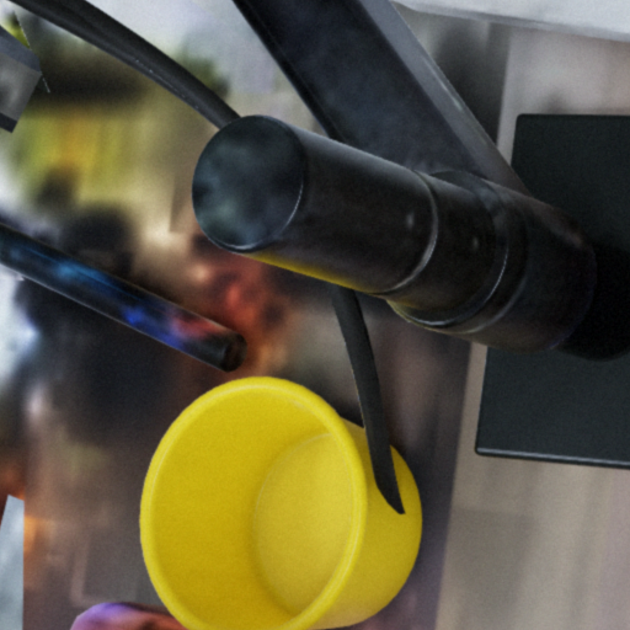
**Question:** Guess how far the dark pen @ (83,284) is from the lens.
**Answer:** Approximately 0.977m.

**Question:** I'd like the distance from the camera to the yellow cup @ (284,549).
**Answer:** The camera is 0.926m from the yellow cup @ (284,549).

**Question:** In this picture, how far from the camera is point (9,251)?
**Answer:** Roughly 0.998m.

